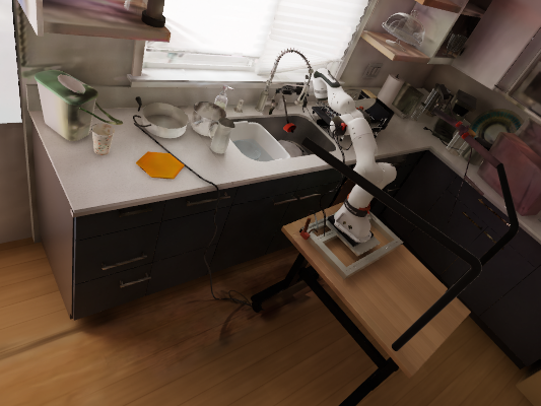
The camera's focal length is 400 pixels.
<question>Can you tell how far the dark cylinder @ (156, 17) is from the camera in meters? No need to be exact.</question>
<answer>approx. 1.5 m</answer>
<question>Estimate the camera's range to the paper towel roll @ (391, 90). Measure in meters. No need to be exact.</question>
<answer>approx. 2.9 m</answer>
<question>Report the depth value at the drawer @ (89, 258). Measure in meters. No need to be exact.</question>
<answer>approx. 1.7 m</answer>
